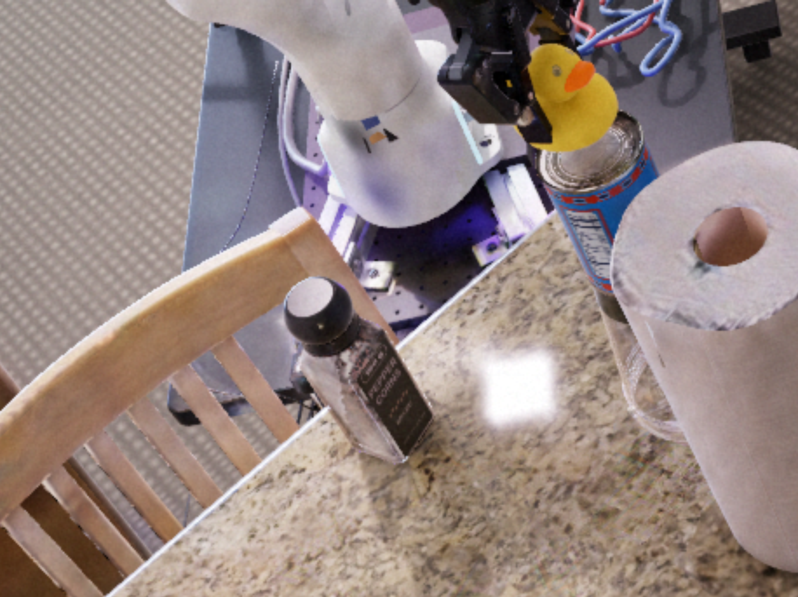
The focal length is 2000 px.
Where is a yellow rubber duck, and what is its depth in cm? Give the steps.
Pixel: (584, 103)
Edges: (571, 50), (576, 149)
Size in pixels = √((576 - 571)² + (149 - 50)²) = 99 px
True size ≈ 6.4 cm
Distance = focal length · true size / size in pixels = 2000 · 6.4 / 99 = 129.3 cm
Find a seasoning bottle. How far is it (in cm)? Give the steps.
Pixel: (375, 387)
Edges: (333, 417), (409, 372)
Size in pixels = √((409 - 333)² + (417 - 372)²) = 88 px
True size ≈ 7.1 cm
Distance = focal length · true size / size in pixels = 2000 · 7.1 / 88 = 161.4 cm
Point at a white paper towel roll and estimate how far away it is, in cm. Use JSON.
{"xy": [743, 342], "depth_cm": 117.9}
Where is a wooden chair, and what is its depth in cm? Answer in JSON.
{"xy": [117, 350], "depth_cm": 167.0}
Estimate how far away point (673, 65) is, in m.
2.074
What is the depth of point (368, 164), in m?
1.922
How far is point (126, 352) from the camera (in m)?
1.674
